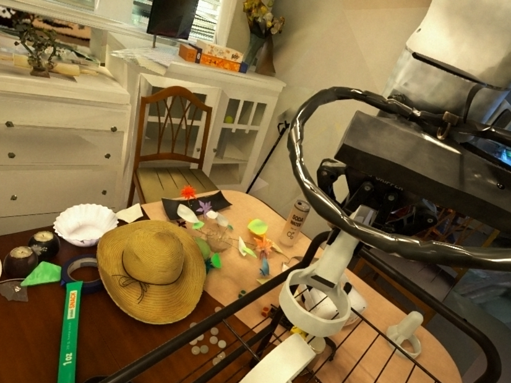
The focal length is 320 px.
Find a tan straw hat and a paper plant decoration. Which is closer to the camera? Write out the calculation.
Tan straw hat: pixel (161, 278), depth ≈ 72.8 cm
Paper plant decoration: pixel (221, 219), depth ≈ 103.5 cm
Comparison: 72.8 < 103.5
Answer: tan straw hat
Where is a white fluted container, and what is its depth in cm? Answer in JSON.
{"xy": [92, 223], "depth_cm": 91.6}
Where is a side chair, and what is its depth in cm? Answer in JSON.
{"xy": [165, 187], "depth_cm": 178.3}
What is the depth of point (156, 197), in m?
1.680
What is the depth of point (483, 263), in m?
0.130
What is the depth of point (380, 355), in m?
0.854
